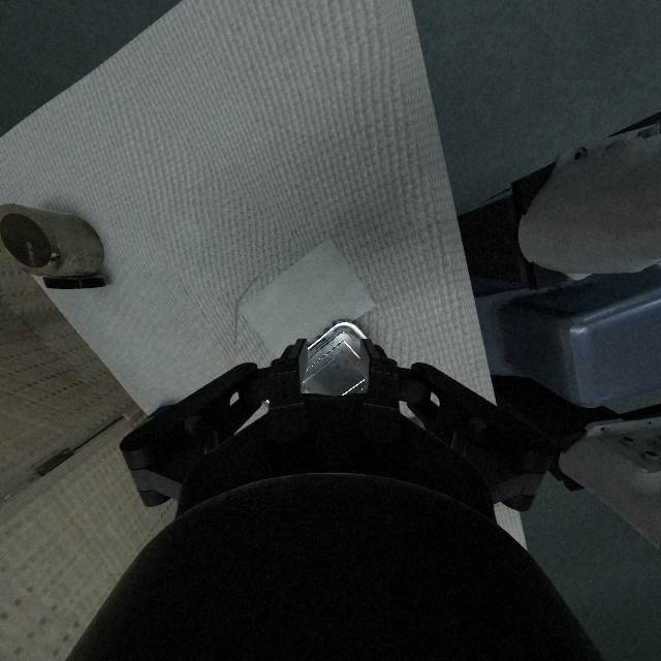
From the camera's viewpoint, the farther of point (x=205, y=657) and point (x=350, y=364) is point (x=350, y=364).
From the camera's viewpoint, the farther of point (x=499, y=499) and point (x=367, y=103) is point (x=367, y=103).
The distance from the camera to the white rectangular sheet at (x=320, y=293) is 37.1 centimetres.
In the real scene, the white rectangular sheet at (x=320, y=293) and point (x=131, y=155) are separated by 36.2 centimetres, point to point.
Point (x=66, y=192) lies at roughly 34.3 centimetres from the camera.
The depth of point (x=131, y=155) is 32.0 centimetres.
